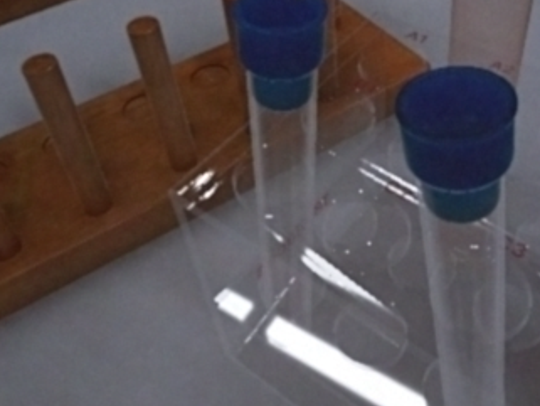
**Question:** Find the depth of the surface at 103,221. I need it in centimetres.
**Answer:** ~20.7 cm

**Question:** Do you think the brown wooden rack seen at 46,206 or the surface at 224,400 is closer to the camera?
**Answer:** the surface at 224,400

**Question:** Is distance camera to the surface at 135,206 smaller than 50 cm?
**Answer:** yep

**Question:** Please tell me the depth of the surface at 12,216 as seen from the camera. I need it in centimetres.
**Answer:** ~21.3 cm

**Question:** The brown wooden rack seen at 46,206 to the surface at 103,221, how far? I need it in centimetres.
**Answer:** ~2.3 cm

